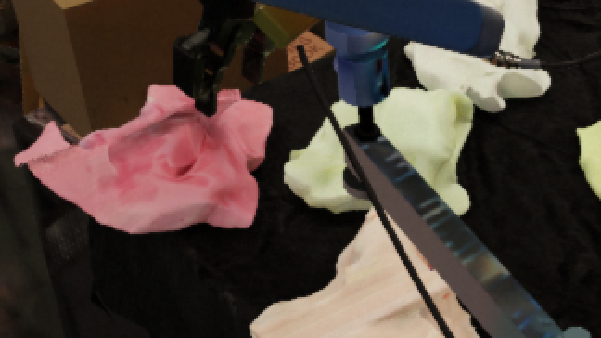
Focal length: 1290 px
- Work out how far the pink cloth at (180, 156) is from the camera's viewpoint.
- 1.34 m
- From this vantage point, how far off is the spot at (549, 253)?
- 1.27 m
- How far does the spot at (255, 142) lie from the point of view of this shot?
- 1.39 m
